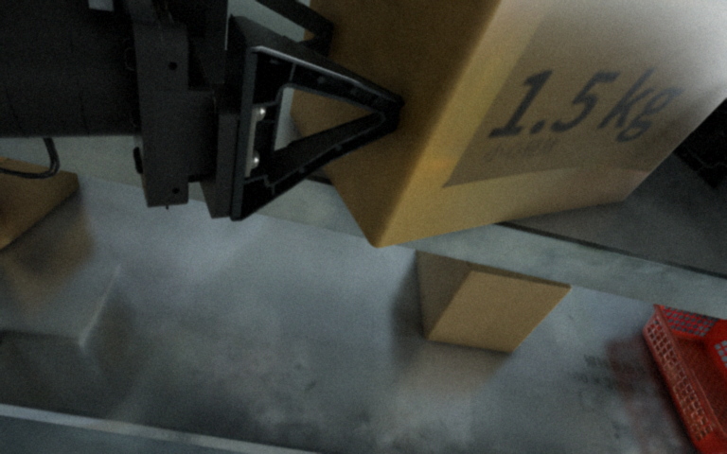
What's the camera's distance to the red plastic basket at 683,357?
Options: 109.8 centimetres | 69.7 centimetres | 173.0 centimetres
69.7 centimetres
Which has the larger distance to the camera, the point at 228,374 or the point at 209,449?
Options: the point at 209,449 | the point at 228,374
the point at 209,449
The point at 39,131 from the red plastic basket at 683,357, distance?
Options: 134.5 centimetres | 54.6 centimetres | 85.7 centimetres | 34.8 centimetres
85.7 centimetres
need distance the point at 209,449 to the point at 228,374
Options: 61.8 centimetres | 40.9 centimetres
40.9 centimetres
